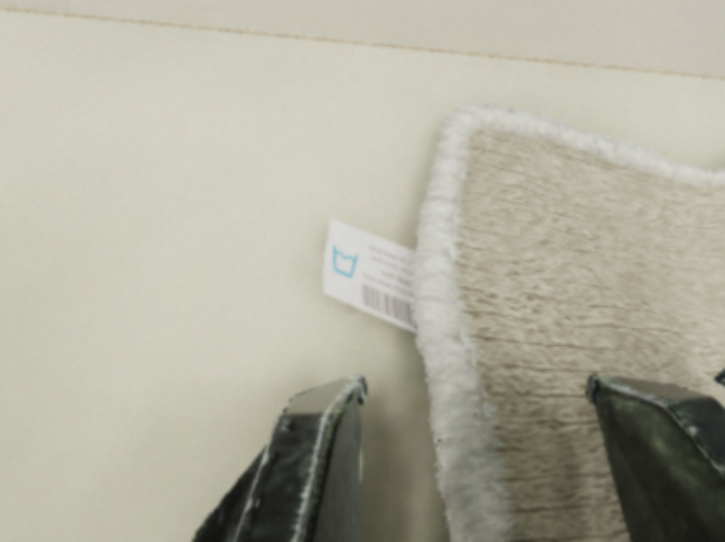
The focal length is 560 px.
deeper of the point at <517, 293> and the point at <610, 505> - The point at <517, 293>
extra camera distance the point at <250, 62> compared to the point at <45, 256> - 5.4 cm
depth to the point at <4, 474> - 11.0 cm
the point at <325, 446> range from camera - 6.8 cm
